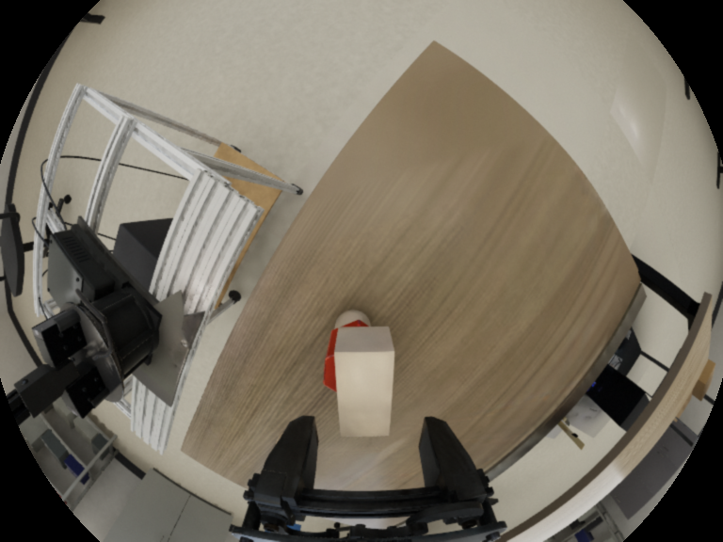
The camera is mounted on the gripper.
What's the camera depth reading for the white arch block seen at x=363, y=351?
12.2 centimetres.
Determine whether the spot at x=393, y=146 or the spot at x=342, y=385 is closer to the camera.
The spot at x=342, y=385.
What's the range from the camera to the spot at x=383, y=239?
21.0 centimetres.
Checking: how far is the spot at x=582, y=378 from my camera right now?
25.1 centimetres.
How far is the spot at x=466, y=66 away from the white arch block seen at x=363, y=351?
25.2 centimetres.
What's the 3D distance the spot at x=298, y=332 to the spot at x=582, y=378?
38.3 centimetres.
